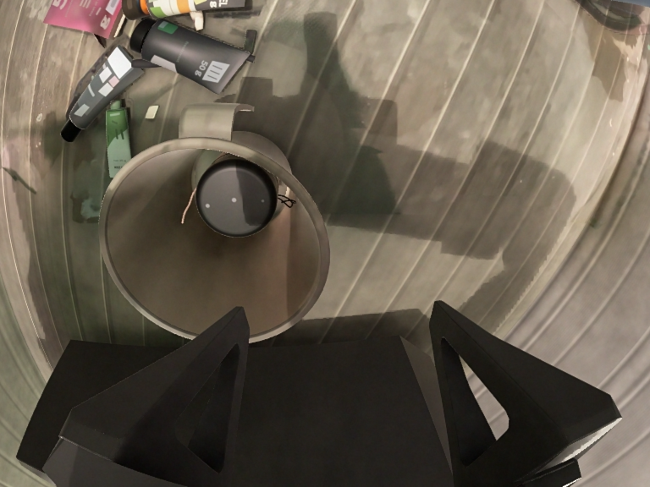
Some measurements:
Looking at this frame, should the TCP go left to align with the black tube at pixel (212, 59)?

yes

For the fingers to point straight at the spot at (62, 63), how much horizontal and vertical travel is needed?

left by 0.288 m; up by 0.154 m

tcp to the black cylinder along the approach axis, how far

0.117 m

Forward distance along the gripper's pointing direction, fingertips to the black tube at pixel (212, 59)?

0.171 m

How far do the arm's fingertips sit from the spot at (212, 189)?

0.148 m

What is the projected distance from the fingertips to the spot at (62, 63) along the approach direction?

0.167 m

Give me the side offset to the black cylinder, measured from the fingertips.

left by 0.076 m

Looking at the gripper, is the spot at (368, 242) off to its left or its right?

right

